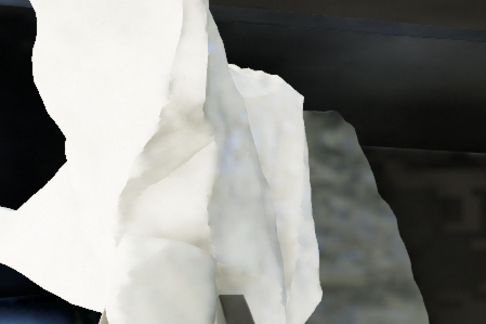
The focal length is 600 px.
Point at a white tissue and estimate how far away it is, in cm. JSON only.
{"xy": [123, 47], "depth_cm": 12.8}
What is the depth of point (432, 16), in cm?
51.0
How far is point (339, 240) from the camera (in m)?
0.408
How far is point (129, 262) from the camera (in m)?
0.143
